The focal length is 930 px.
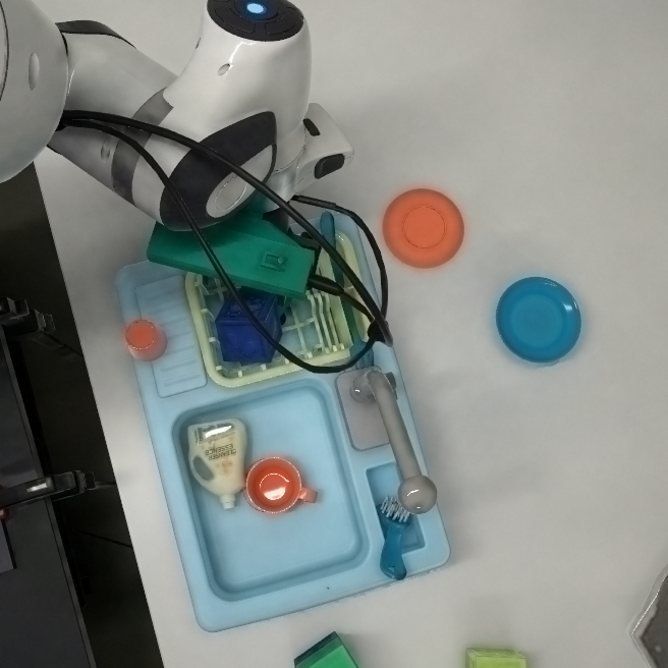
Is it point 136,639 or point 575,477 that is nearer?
point 575,477

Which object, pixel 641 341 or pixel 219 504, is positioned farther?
pixel 641 341

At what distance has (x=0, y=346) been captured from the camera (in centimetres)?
94.4

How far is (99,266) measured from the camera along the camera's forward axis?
3.535ft

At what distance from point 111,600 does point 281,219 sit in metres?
1.072

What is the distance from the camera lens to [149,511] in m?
1.038

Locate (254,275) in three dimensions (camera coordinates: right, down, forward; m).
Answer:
(-0.064, -0.047, 0.743)

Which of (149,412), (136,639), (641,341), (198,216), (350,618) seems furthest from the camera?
(136,639)

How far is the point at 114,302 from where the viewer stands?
42.21 inches

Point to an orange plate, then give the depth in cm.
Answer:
[421,239], 110.0 cm

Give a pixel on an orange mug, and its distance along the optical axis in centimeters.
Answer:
(281, 493), 101.3 centimeters

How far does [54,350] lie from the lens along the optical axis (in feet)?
3.897

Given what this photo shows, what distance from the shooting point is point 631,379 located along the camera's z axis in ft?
3.608

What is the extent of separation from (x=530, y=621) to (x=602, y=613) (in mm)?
83

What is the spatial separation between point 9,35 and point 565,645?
893 mm

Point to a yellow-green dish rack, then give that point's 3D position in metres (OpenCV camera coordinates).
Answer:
[251,377], at (-0.086, 0.045, 0.964)

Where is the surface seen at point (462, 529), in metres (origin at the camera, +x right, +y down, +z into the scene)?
(0.145, 0.220, 1.059)

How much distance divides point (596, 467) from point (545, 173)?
355mm

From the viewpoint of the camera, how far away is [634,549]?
3.506 ft

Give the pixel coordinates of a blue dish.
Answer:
[529,309]

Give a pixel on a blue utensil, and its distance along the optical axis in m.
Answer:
(385, 511), 0.974 m

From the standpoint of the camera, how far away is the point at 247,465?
3.330ft
